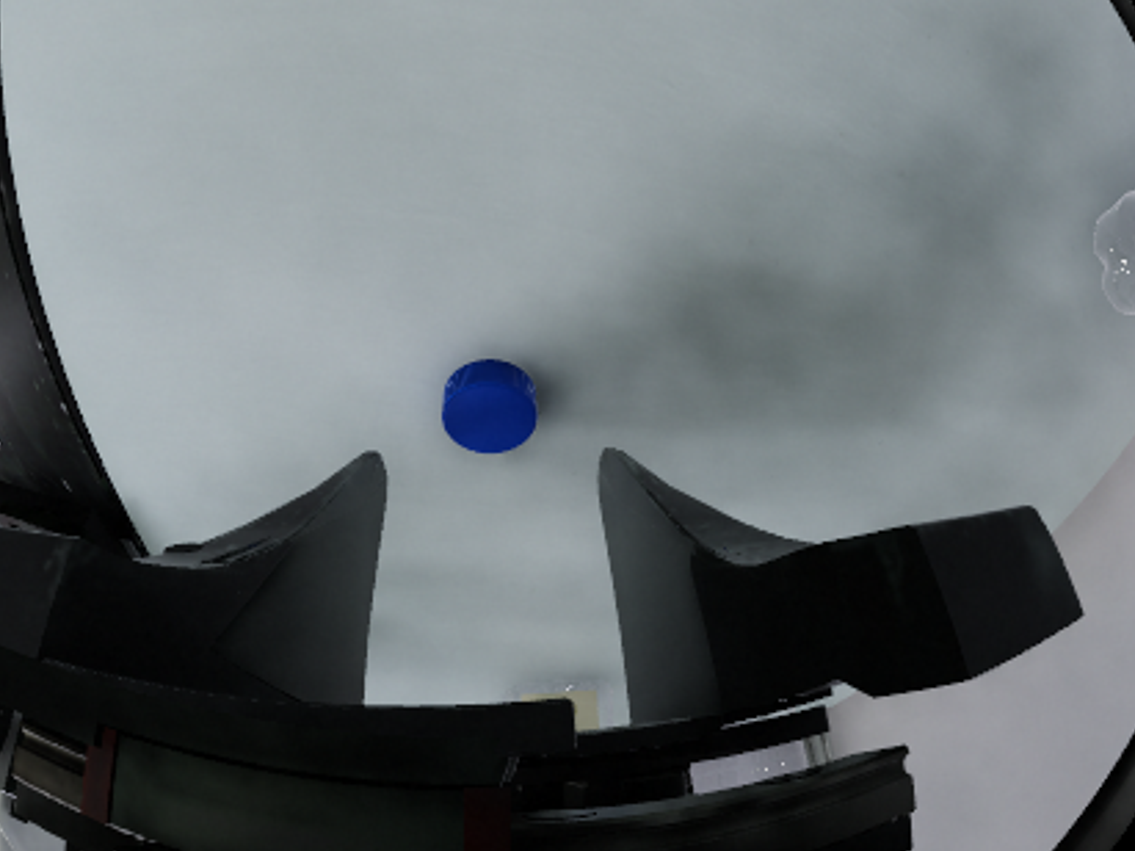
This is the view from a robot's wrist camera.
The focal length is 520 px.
The blue bottle cap width? (Unit: inches) Reply in plain English.
Answer:
Best guess: 1.1 inches.
